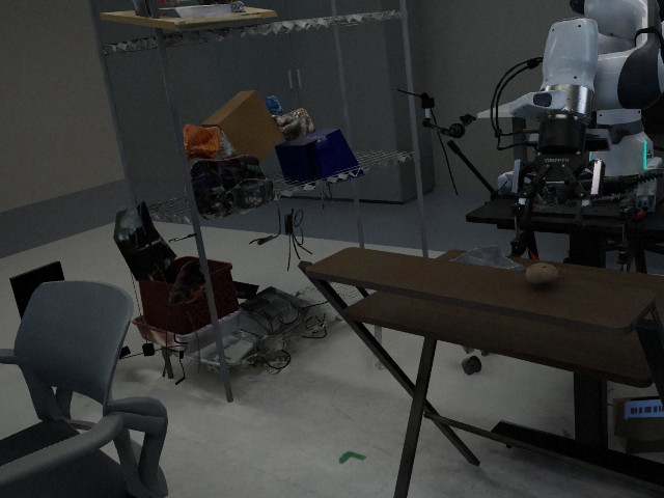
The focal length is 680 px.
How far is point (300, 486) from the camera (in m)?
2.05
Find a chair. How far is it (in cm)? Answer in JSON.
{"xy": [71, 349], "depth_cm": 152.1}
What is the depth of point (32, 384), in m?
1.62
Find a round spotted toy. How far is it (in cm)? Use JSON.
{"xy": [545, 272], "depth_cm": 109.2}
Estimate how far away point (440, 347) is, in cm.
282.1
